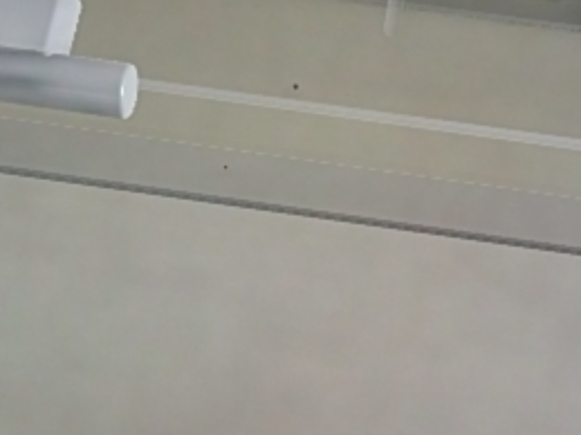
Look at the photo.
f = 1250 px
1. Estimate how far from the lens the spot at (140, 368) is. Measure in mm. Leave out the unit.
285
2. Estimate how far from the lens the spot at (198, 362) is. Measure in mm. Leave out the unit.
285
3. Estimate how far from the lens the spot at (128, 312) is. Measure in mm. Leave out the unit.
290
